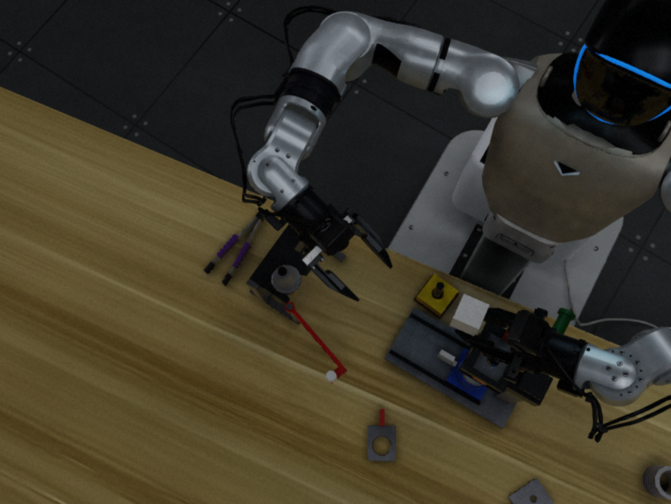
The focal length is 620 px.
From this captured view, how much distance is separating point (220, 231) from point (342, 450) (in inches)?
16.46

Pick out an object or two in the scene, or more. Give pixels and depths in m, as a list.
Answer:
- small plate (538, 491): 0.917 m
- sleeve (655, 488): 0.879 m
- grey tapered cone (290, 280): 0.909 m
- white block (470, 312): 0.690 m
- dark grey rack (293, 252): 0.948 m

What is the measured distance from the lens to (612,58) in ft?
1.801

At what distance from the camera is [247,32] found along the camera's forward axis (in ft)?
6.767

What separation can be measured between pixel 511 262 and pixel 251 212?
1.798 feet

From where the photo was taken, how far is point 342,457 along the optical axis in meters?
0.952

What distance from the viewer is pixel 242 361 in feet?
3.291

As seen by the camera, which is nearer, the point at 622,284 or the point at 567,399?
the point at 567,399

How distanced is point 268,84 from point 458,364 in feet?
4.338

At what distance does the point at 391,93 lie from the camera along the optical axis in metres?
1.970

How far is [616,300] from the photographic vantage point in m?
1.741

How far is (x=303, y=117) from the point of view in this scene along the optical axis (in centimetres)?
72.3

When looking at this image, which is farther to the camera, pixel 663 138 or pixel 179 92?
pixel 179 92

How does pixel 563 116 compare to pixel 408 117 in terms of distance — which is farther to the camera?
pixel 408 117

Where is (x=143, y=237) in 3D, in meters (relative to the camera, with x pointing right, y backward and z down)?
(-0.331, -1.075, -0.025)

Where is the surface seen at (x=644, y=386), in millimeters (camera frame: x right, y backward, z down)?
(324, -642, 141)

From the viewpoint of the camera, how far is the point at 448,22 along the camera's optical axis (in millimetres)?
2036

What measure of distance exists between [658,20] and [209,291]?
75.4cm
